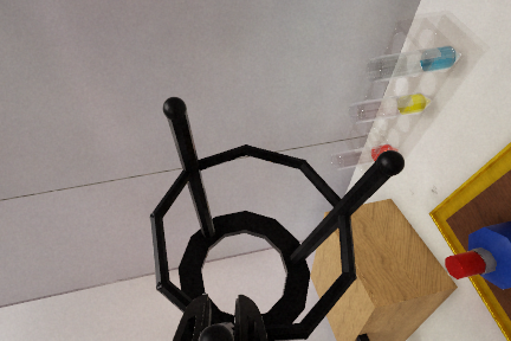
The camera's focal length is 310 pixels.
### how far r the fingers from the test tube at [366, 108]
Approx. 37.1 cm

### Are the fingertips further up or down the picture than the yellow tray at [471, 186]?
Down

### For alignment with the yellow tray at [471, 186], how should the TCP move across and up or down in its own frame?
Right by 30.9 cm; down by 10.0 cm

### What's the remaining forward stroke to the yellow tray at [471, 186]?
Approx. 26.5 cm

